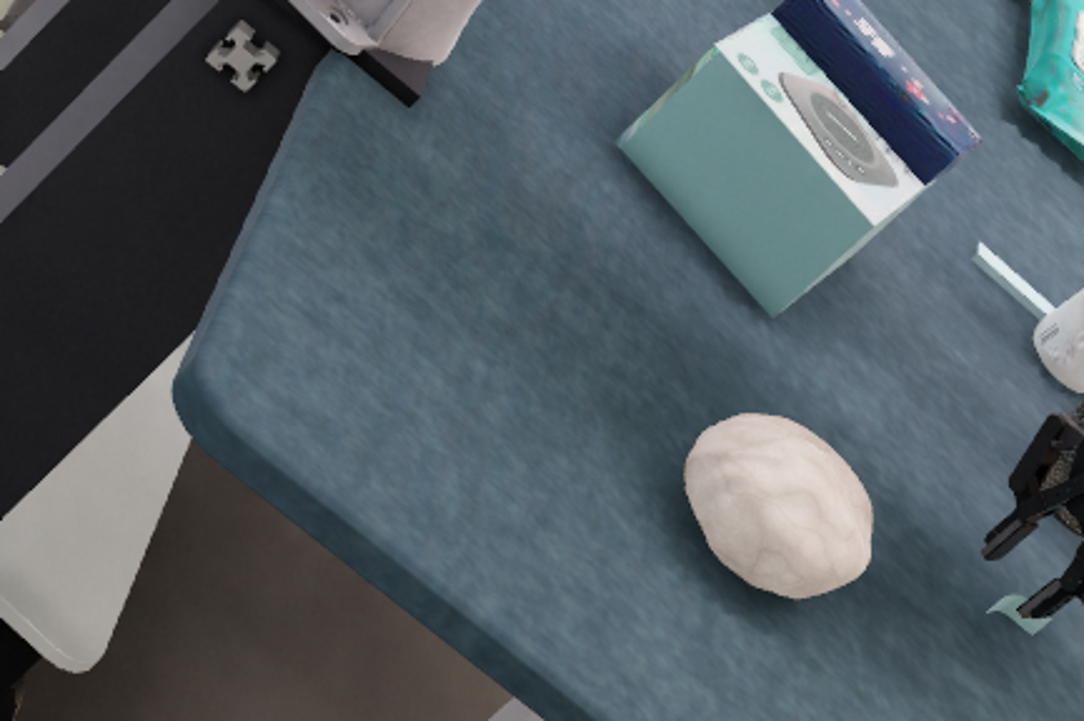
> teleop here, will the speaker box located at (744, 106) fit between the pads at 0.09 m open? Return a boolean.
False
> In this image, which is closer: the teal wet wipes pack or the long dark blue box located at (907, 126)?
long dark blue box
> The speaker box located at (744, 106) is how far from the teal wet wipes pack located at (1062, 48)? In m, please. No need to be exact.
0.6
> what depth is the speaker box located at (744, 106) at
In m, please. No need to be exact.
2.9
